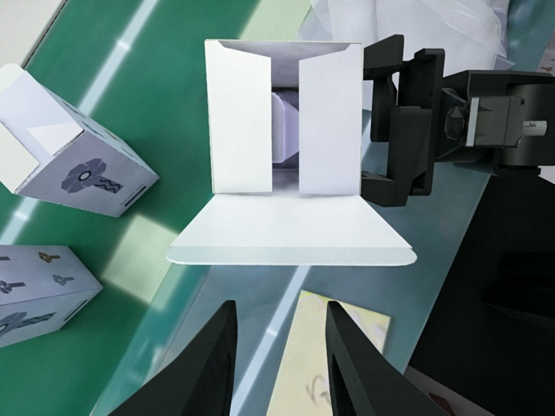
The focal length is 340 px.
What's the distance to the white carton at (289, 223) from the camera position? 12.0 cm
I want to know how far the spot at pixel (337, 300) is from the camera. 39.5 cm
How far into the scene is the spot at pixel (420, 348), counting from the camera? 86.5 cm
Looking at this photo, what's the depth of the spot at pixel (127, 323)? 40.3 cm
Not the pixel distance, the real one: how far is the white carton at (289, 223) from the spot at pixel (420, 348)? 89.7 cm
